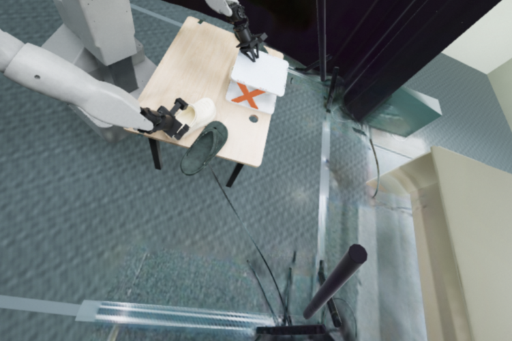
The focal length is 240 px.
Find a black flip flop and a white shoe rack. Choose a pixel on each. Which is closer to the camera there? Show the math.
Black flip flop: pixel (205, 151), depth ≈ 104.4 cm
White shoe rack: pixel (259, 75), depth ≈ 115.9 cm
Comparison: 104.4 < 115.9
Closer: black flip flop
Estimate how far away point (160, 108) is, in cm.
93.1
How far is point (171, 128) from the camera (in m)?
0.909
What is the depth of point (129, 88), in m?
1.411
